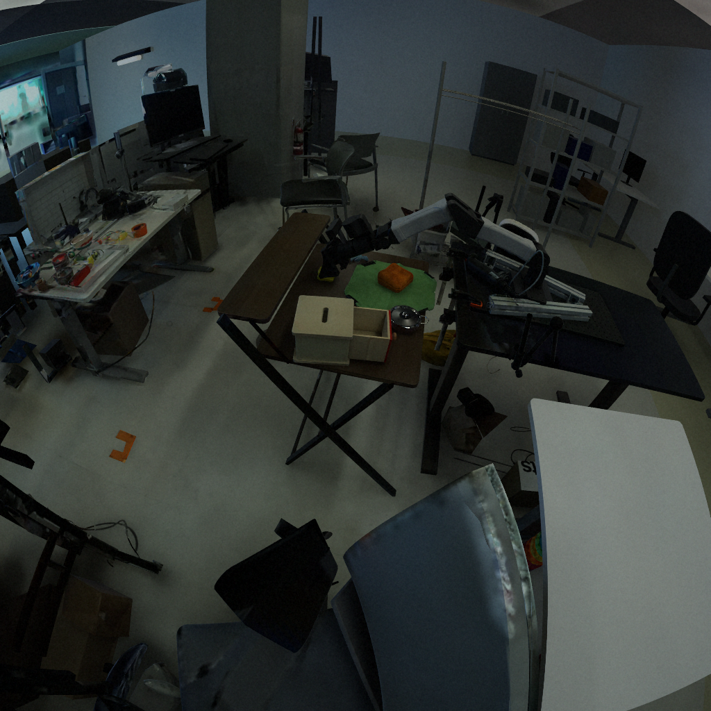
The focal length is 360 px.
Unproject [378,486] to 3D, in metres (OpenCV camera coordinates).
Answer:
(0.097, 0.547, 1.422)

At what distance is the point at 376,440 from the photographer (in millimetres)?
1578

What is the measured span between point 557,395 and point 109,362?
102.88 inches

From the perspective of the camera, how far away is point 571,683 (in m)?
0.383

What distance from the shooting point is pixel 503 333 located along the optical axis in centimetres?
97.0

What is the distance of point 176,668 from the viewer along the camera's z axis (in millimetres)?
805

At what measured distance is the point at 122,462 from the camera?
4.454ft

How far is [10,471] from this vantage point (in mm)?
1174

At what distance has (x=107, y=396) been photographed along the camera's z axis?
5.222 feet

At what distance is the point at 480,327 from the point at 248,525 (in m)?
1.117

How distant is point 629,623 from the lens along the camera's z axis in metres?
0.448

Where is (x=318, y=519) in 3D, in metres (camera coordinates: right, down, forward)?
(-0.147, 0.646, 1.304)

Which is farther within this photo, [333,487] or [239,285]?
[333,487]

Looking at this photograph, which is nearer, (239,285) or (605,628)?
(605,628)

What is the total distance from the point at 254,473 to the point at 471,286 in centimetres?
112.6

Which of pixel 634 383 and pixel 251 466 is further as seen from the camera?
pixel 251 466

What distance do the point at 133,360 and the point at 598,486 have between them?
2.184 meters
